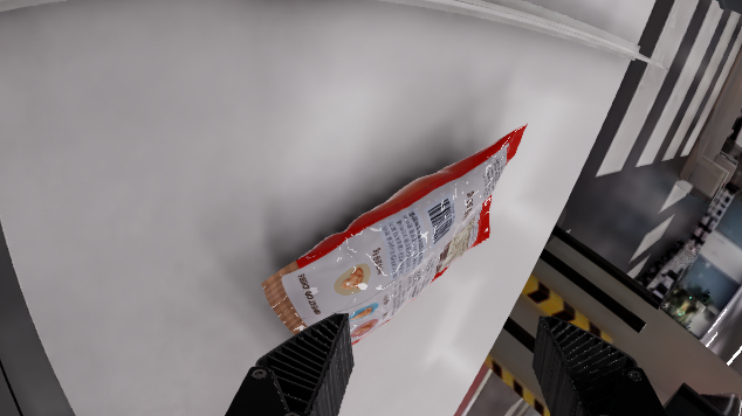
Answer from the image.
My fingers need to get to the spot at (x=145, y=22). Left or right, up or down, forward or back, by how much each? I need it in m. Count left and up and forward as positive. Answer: (0.122, 0.136, 0.006)
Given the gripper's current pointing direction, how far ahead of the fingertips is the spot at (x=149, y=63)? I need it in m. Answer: 0.012
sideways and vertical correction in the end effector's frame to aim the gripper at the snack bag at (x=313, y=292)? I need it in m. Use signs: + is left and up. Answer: (0.078, -0.025)
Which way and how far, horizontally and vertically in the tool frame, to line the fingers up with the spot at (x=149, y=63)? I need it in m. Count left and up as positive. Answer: (0.125, 0.118)
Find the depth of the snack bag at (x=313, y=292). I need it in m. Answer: 0.278
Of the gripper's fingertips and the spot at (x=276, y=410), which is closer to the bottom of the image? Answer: the spot at (x=276, y=410)
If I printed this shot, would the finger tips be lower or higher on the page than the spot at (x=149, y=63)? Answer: lower
